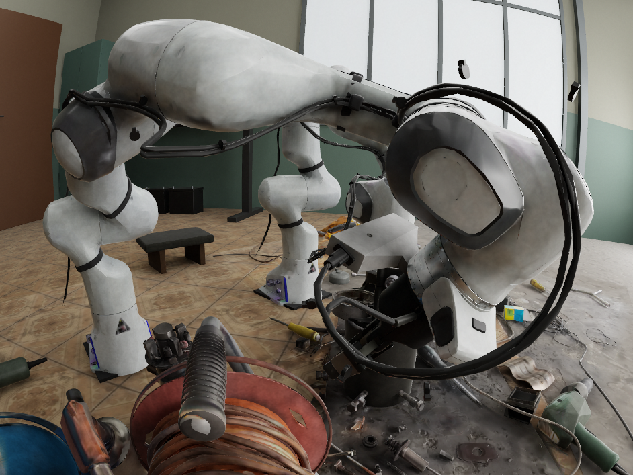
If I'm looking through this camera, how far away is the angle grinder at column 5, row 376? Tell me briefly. Depth: 500 mm.
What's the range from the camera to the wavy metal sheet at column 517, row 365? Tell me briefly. 651 mm.
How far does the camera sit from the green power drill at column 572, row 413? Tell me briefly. Close to 430 mm.
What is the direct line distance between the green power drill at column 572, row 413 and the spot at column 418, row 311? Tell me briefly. Roughly 436 mm.
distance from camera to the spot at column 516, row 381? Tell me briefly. Roughly 626 mm from the viewpoint.
